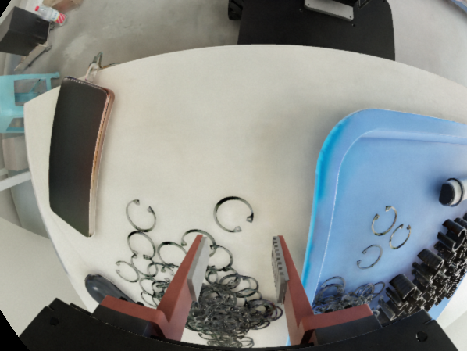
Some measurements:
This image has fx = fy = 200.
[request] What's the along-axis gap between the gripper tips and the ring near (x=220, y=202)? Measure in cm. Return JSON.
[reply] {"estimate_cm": 4.6}
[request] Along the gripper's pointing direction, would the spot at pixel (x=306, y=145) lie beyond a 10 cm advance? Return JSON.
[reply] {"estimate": false}
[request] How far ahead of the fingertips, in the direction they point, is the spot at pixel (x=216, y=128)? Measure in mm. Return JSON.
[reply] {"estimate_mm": 48}
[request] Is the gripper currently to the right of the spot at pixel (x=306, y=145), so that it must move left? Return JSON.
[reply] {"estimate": false}
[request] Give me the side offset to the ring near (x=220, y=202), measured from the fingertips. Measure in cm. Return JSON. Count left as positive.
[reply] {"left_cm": 1.8}
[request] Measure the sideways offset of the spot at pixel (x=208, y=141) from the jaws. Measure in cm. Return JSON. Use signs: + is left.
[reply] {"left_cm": 2.6}
